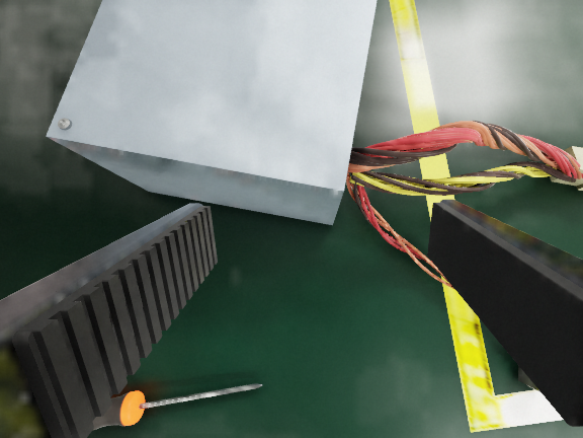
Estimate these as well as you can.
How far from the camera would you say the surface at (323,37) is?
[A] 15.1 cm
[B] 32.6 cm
A
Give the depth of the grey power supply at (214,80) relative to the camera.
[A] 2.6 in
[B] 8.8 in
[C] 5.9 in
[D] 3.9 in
C
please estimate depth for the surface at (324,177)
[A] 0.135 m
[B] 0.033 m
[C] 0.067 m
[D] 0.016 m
A
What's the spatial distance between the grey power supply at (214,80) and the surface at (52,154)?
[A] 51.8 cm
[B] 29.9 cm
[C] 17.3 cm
C
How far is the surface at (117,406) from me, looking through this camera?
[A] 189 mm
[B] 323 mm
A
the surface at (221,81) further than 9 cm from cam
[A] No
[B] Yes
B
